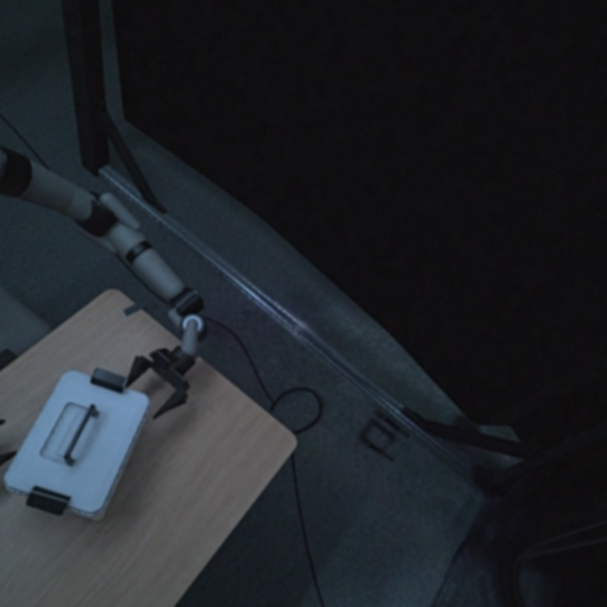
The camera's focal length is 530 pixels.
(1) Is the white box lid at (65, 446) or the point at (400, 273) the nearer one?
Solution: the white box lid at (65, 446)
(2) Report the point-to-point distance between the white box lid at (65, 446) and the point at (524, 172). In feet, please.
Solution: about 3.7 feet
(3) Does the point at (283, 177) lie farther from the camera than the point at (47, 422)?
Solution: yes
(4) Please report the distance between the lens and the point at (524, 172). In feet, please.
Solution: about 4.1 feet
(5) By how much does the camera's distance to the point at (370, 226) exceed its distance to the point at (27, 393)? In feet, please.
Solution: about 1.9 feet
